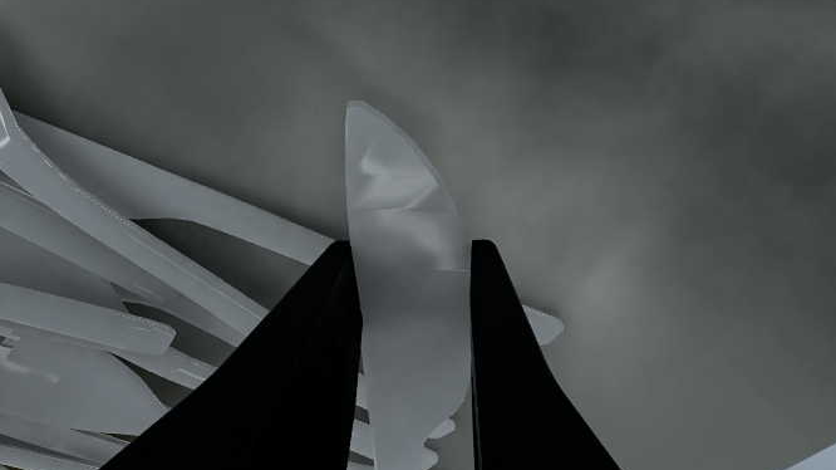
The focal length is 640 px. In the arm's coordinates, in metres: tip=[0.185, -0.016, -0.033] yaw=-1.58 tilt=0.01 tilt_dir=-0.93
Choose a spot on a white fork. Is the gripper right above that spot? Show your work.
White fork: at (147, 336)
Where the gripper would land: (426, 158)
Gap right in the picture ≈ -0.060 m
Gap up in the picture ≈ -0.038 m
Picture right, in the arm's axes = (cos(yaw), sin(yaw)) = (cos(-1.58), sin(-1.58)) = (-0.009, -1.000)
Picture up, in the arm's axes = (-sin(yaw), cos(yaw)) = (1.000, -0.009)
Move = gap right * picture right + gap up * picture up = -0.060 * (-0.009, -1.000) + (-0.038) * (1.000, -0.009) = (-0.037, 0.060) m
New position = tip + move = (0.185, -0.016) + (-0.037, 0.060) = (0.148, 0.044) m
Distance to move = sqrt((-0.037)^2 + 0.060^2) = 0.070 m
Lined up (within 0.02 m)? 0.070 >= 0.02, so no
